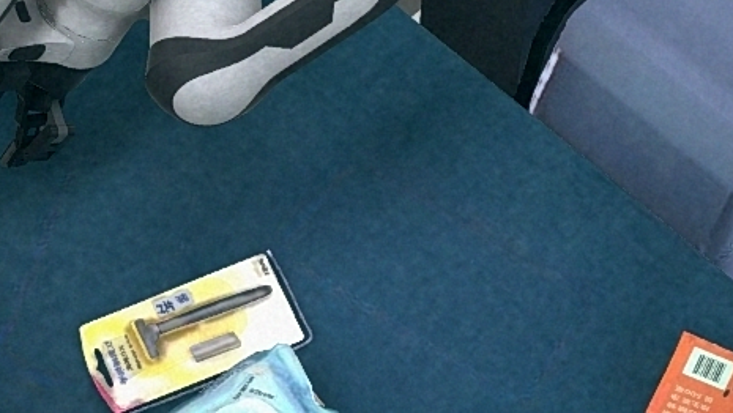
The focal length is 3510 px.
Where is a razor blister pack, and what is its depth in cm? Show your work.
Location: (215, 330)
Edges: (90, 373), (283, 296)
Size in pixels = √((283 - 90)² + (373 - 296)²) = 208 px
Physical size ≈ 18.8 cm
Depth = focal length × physical size / size in pixels = 3510 × 18.8 / 208 = 317.2 cm
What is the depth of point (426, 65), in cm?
330.8
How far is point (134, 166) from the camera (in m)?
3.246
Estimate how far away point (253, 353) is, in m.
3.091
